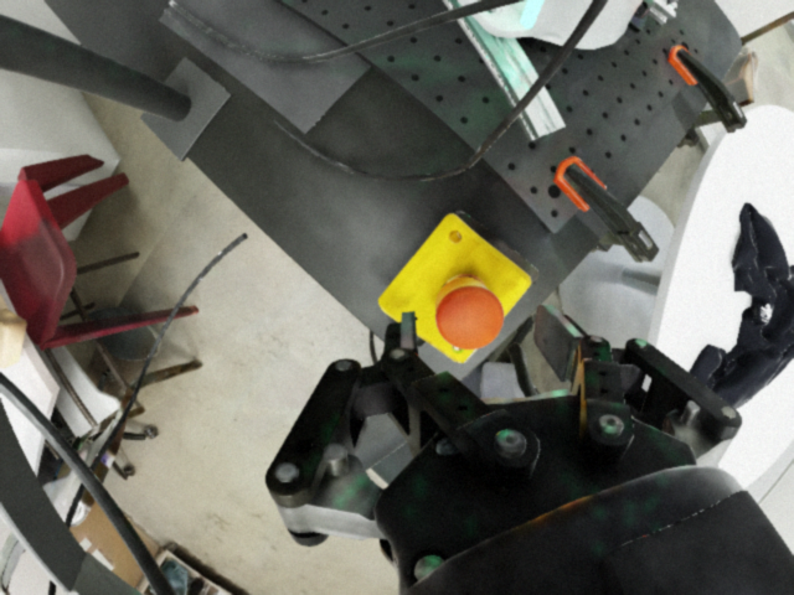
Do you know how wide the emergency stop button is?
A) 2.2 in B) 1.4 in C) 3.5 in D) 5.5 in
B

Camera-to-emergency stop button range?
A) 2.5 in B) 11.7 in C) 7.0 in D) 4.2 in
C

